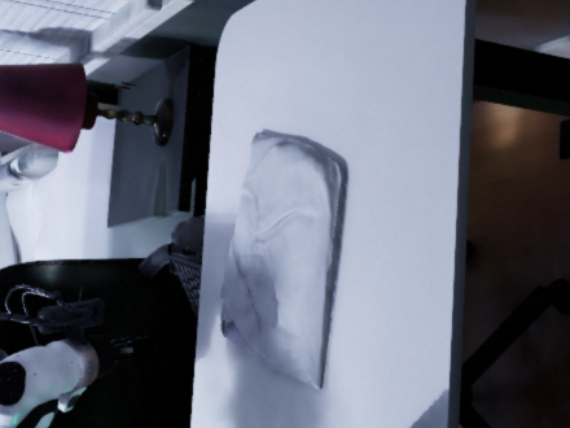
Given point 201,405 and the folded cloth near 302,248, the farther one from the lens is point 201,405.
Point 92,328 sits 235 cm from the camera.
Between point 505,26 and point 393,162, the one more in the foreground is point 393,162.
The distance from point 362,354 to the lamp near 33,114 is 111 cm.
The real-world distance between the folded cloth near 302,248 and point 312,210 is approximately 5 cm.
